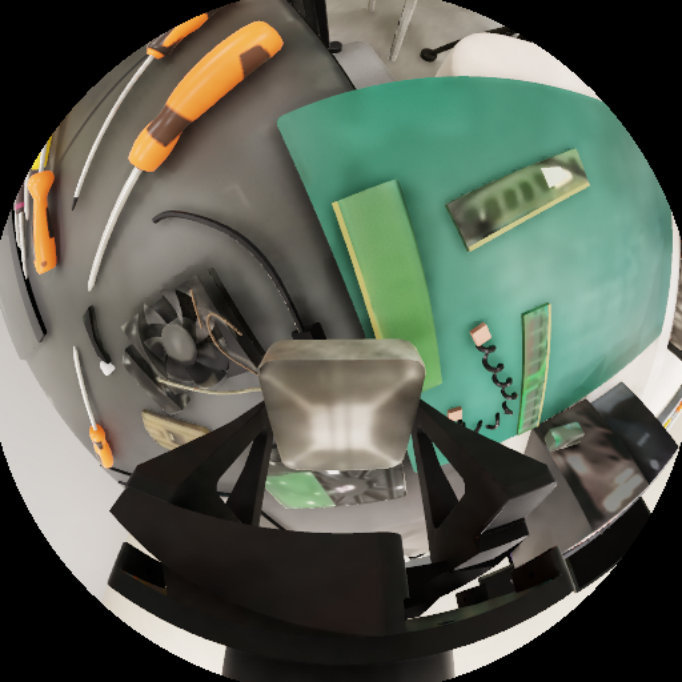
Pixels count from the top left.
The black cooling fan at (172, 345) is at a depth of 0.147 meters.
Between the black cable at (317, 331) and the green work mat at (358, 143), the one that comes first in depth is the green work mat.
Out of pixel (565, 356) and the green ram stick at (553, 183), the one further from the camera is pixel (565, 356).
The direct distance between the black cable at (317, 331) and pixel (263, 120) works out to 0.139 meters.
The range from the camera to the orange screwdriver at (181, 113) is 0.074 meters.
The scene depth at pixel (378, 457) is 0.120 meters.
